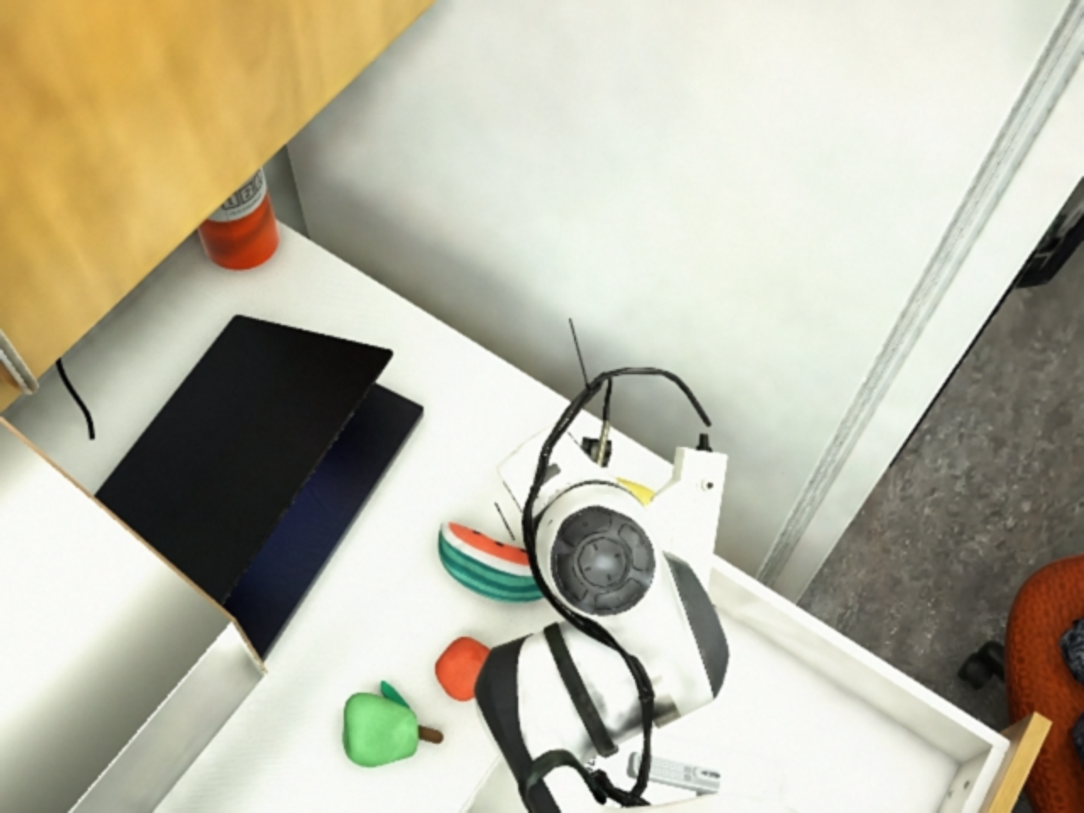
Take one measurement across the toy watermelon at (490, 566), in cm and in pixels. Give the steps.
Real size ≈ 5.2 cm
Opposite edges: (480, 594), (499, 542)
Apparent size = √((499 − 480)² + (594 − 542)²) = 55 px
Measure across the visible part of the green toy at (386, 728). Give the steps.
Real size ≈ 6.4 cm
Opposite edges: (369, 692), (401, 759)
Apparent size = √((401 − 369)² + (759 − 692)²) = 74 px
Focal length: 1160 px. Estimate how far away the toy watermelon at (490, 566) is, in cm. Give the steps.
Depth = focal length × real size ÷ apparent size = 1160 × 5.2 ÷ 55 = 109.7 cm
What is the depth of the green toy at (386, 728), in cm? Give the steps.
Depth = focal length × real size ÷ apparent size = 1160 × 6.4 ÷ 74 = 100.3 cm
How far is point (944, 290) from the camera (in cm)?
88.4
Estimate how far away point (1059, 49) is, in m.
0.68
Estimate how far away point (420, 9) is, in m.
0.79
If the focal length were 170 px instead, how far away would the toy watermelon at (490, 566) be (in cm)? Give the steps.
Depth = focal length × real size ÷ apparent size = 170 × 5.2 ÷ 55 = 16.1 cm
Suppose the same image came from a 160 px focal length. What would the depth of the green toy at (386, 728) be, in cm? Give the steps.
Depth = focal length × real size ÷ apparent size = 160 × 6.4 ÷ 74 = 13.8 cm
